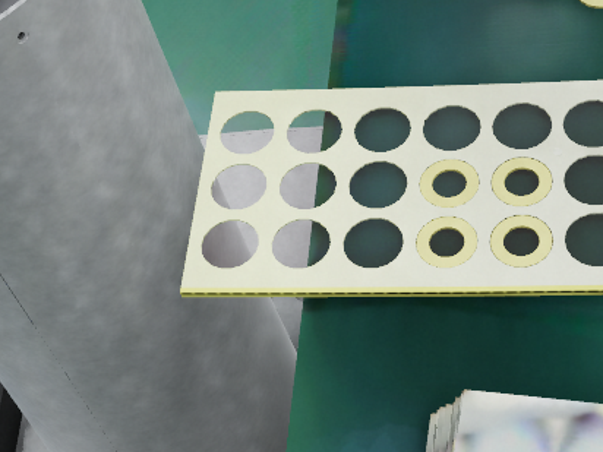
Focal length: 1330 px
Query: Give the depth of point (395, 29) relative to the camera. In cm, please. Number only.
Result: 58
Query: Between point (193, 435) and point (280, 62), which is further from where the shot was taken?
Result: point (280, 62)
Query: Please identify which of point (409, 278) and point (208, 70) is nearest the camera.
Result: point (409, 278)
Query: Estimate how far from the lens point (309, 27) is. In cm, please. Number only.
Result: 161
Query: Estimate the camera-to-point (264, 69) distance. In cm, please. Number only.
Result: 159
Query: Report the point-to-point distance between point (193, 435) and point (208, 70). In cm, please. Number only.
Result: 85
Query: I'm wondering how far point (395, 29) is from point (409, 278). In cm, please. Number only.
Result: 13
